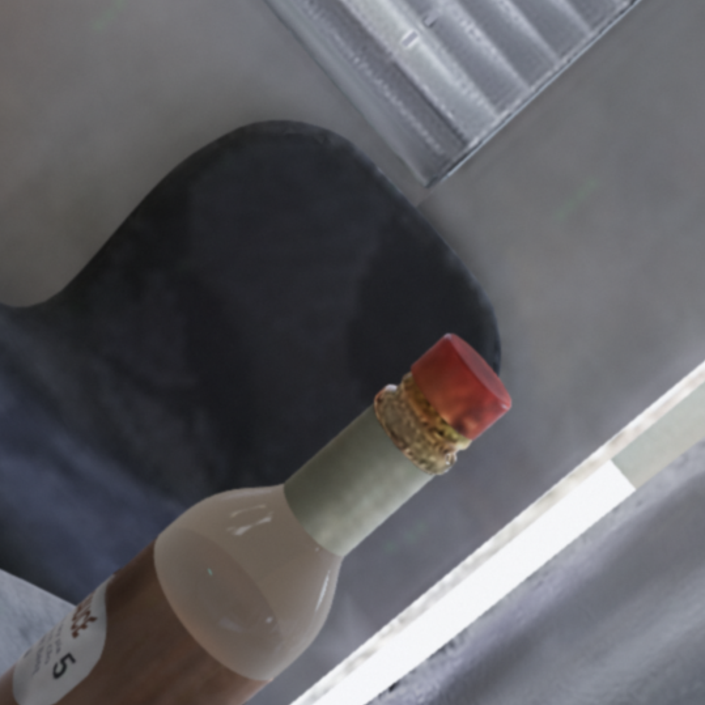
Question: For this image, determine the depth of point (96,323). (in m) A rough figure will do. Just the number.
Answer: 1.3

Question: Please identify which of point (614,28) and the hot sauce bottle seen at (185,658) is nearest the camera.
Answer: hot sauce bottle seen at (185,658)

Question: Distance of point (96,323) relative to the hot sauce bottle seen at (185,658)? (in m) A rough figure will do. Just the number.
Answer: 1.1

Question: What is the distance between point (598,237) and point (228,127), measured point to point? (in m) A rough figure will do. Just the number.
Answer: 0.5

